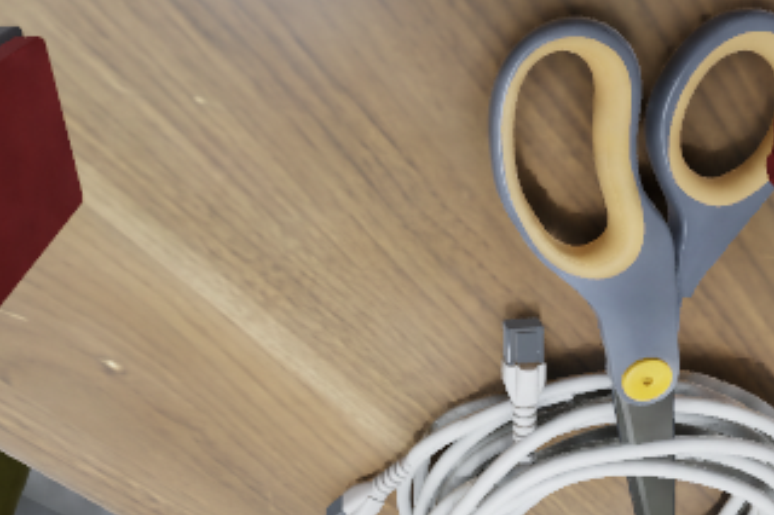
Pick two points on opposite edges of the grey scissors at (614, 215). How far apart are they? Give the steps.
Actual size ≈ 6.7 cm
Edge pixels: (500, 201), (737, 232)
Apparent size = √((737 - 500)² + (232 - 201)²) = 239 px
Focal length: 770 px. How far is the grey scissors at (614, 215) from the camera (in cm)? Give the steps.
Distance = focal length · actual size / apparent size = 770 · 6.7 / 239 = 21.6 cm
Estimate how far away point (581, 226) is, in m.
0.233
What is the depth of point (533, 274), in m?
0.244
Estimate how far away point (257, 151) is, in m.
0.211
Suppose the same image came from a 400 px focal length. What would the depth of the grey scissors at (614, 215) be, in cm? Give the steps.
Distance = focal length · actual size / apparent size = 400 · 6.7 / 239 = 11.2 cm
